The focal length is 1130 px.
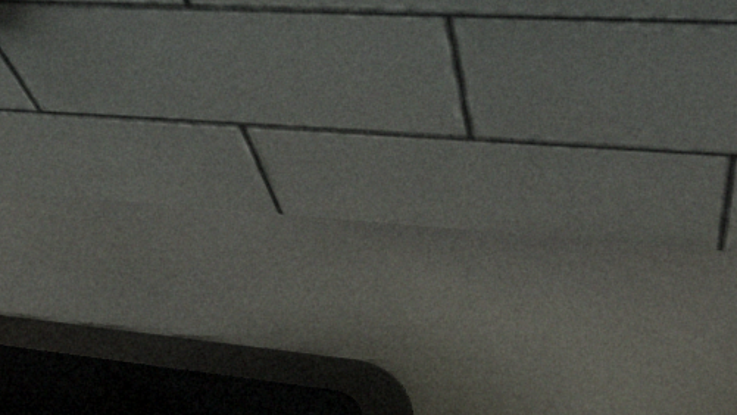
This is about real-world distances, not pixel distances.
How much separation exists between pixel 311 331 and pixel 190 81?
2.46 inches

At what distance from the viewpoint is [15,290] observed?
0.273 meters

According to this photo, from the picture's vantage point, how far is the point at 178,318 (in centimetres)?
26.1

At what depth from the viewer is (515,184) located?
0.240 m

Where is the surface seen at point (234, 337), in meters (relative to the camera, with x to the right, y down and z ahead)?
(-0.030, 0.029, 0.256)

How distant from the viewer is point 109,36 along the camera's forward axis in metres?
0.223

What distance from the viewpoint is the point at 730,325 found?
23.6cm

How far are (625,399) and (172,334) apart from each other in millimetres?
100

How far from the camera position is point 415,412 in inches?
9.39

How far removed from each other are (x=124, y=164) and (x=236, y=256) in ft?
0.113

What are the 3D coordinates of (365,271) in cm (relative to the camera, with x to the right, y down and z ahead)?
(-0.1, 1.4, 25.9)

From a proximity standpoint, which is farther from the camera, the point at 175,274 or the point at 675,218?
the point at 175,274

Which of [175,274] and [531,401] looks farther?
[175,274]

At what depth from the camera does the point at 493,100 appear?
8.51 inches

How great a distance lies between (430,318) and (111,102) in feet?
0.276

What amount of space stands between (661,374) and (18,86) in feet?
0.490

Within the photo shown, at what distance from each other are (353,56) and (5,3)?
0.071 metres

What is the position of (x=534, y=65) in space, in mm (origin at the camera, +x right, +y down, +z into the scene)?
(30, -26, 205)

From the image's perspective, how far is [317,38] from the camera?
0.691 feet

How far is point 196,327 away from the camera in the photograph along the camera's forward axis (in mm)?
259
